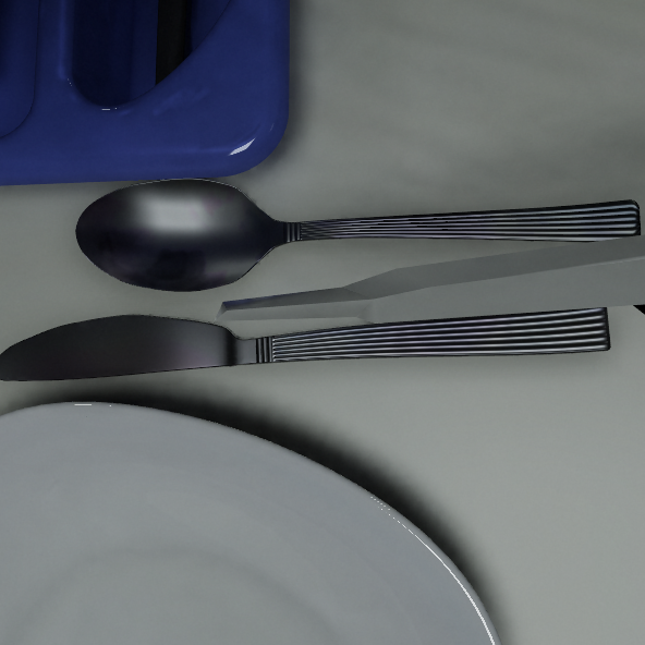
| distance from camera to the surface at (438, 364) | 0.297 metres. |
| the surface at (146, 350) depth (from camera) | 0.308 metres. |
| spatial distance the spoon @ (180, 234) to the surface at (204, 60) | 0.065 metres. |
